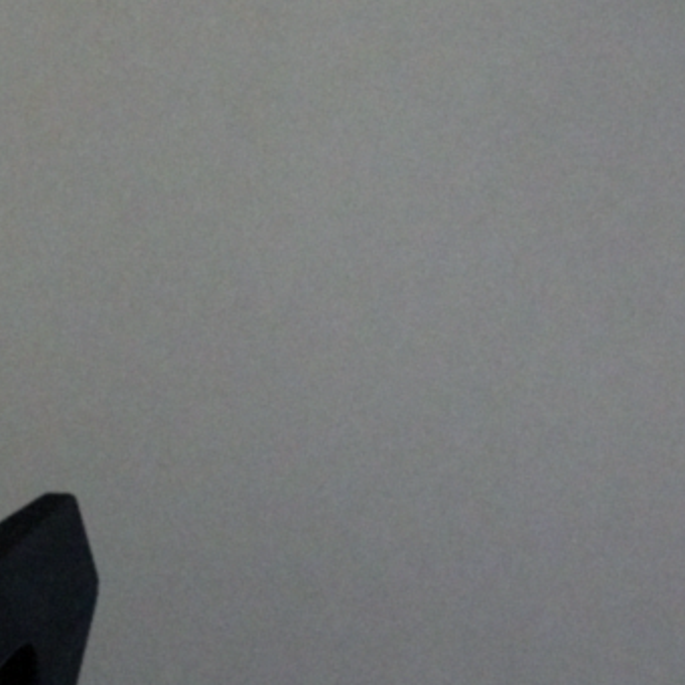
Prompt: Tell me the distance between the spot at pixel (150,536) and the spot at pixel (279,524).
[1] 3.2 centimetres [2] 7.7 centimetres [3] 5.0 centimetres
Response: [1]

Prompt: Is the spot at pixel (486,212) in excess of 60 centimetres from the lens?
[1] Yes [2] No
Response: [2]

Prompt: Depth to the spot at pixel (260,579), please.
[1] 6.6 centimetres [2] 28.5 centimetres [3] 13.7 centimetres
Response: [2]

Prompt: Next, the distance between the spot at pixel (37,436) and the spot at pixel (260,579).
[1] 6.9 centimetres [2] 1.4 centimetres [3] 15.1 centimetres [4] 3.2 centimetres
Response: [1]

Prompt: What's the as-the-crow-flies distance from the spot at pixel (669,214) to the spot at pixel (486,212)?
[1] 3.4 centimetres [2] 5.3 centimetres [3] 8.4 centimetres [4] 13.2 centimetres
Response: [2]

